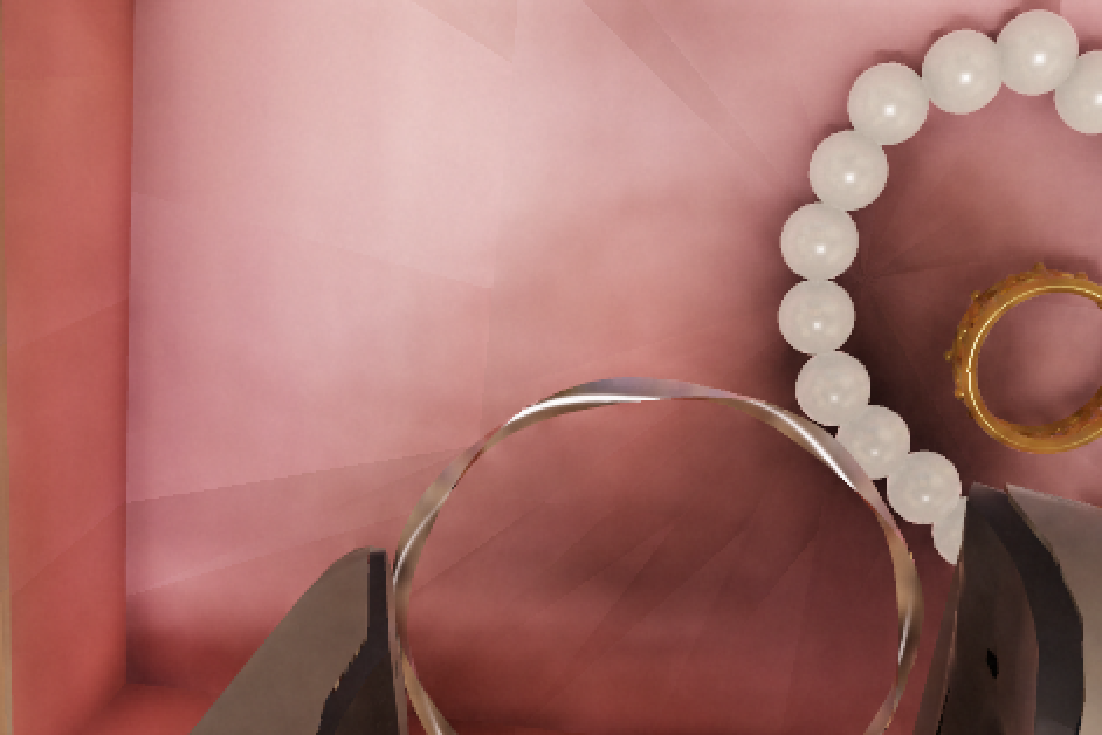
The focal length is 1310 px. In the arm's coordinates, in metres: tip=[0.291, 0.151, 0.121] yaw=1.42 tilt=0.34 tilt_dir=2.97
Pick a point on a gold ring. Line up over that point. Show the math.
Gold ring: at (997, 305)
Where the gripper would land: (662, 433)
Error right in the picture ≈ 0.042 m
Error up in the picture ≈ 0.022 m
Picture right, in the arm's axes = (cos(yaw), sin(yaw)) = (cos(1.42), sin(1.42)) = (0.150, 0.989)
Picture up, in the arm's axes = (-sin(yaw), cos(yaw)) = (-0.989, 0.150)
Move = error right * picture right + error up * picture up = 0.042 * (0.150, 0.989) + 0.022 * (-0.989, 0.150) = (-0.015, 0.045) m
Target = tip + move = (0.291, 0.151) + (-0.015, 0.045) = (0.276, 0.196) m
Distance to move = sqrt((-0.015)^2 + 0.045^2) = 0.047 m
Lined up already (within 0.02 m)? 0.047 >= 0.02, so no
